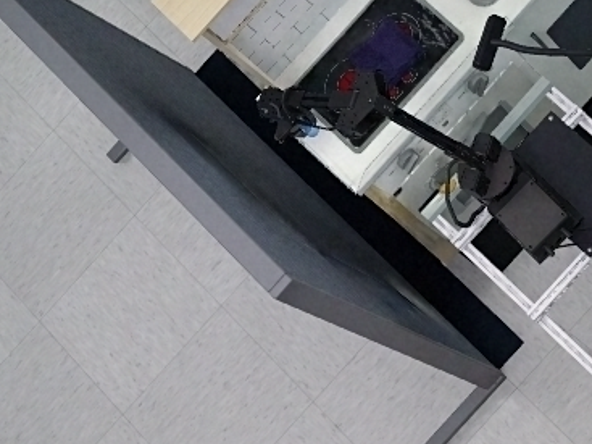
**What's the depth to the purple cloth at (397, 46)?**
12.9 feet

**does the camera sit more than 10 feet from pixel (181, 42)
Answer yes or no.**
Yes

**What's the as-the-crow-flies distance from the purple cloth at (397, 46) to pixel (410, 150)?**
0.6 feet

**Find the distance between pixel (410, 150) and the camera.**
13.0 feet

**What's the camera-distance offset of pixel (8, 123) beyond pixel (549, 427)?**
2.4 feet

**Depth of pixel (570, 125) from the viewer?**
12.6 feet

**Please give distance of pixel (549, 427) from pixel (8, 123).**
4.8 feet

